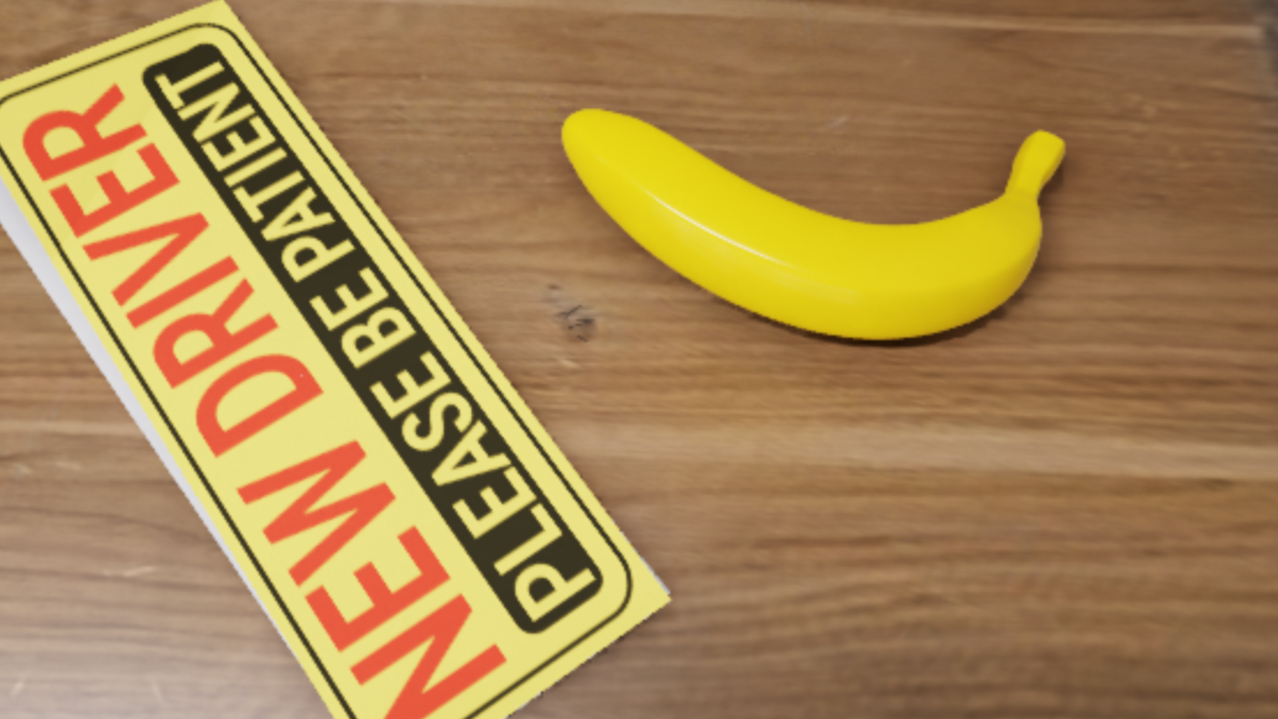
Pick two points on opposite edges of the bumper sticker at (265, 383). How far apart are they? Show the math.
Physical size ≈ 10.0 cm
Endpoints: (169, 452), (425, 270)
Apparent size = √((425 − 169)² + (452 − 270)²) = 314 px
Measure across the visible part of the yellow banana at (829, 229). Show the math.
Physical size ≈ 13.4 cm
Endpoints: (612, 218), (1039, 240)
Apparent size = √((1039 − 612)² + (240 − 218)²) = 428 px
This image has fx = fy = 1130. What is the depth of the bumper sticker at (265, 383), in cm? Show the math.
Distance from the camera = focal length × physical size ÷ apparent size = 1130 × 10.0 ÷ 314 = 36.0 cm
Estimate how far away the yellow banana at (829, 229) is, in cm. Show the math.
Distance from the camera = focal length × physical size ÷ apparent size = 1130 × 13.4 ÷ 428 = 35.4 cm
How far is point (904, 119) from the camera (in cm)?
40.4
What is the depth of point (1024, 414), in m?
0.363
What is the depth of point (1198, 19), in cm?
42.2
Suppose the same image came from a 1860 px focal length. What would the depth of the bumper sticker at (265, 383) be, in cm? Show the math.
Distance from the camera = focal length × physical size ÷ apparent size = 1860 × 10.0 ÷ 314 = 59.2 cm
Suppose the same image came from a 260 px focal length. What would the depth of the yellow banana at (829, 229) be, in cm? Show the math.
Distance from the camera = focal length × physical size ÷ apparent size = 260 × 13.4 ÷ 428 = 8.1 cm
